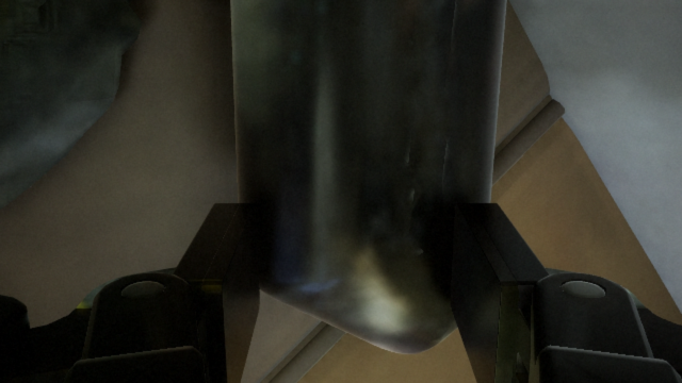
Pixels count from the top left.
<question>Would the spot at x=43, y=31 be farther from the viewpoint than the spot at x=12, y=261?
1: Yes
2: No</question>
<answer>2</answer>
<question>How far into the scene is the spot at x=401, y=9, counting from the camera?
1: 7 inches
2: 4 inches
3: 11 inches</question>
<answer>2</answer>
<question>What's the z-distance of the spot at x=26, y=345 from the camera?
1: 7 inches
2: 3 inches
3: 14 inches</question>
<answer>2</answer>
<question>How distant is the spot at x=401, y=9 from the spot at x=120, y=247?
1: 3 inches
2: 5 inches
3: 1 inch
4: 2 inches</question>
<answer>1</answer>
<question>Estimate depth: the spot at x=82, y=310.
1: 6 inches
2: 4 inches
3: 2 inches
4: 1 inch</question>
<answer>2</answer>
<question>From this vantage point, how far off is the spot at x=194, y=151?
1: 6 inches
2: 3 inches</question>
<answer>1</answer>
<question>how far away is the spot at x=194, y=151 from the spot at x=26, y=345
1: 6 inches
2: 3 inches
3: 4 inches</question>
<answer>2</answer>
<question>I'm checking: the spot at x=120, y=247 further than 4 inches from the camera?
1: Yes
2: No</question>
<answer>1</answer>
